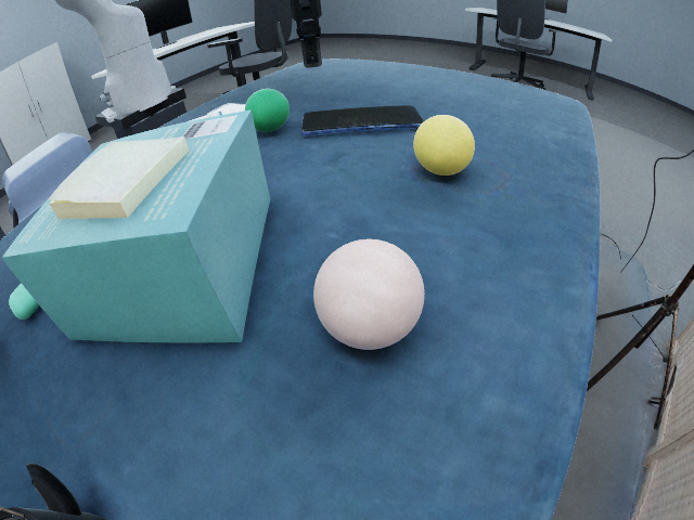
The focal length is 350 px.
At what distance from the camera does the yellow ball at (x=451, y=155) appear? About 0.306 metres.
What is the distance between the camera and the pink ball at (x=385, y=299)? About 0.169 metres.
From the camera's point of view, is the green ball at (x=262, y=108) more than 1 metre away? No.
the depth at the black phone at (x=357, y=119)? About 0.445 metres.
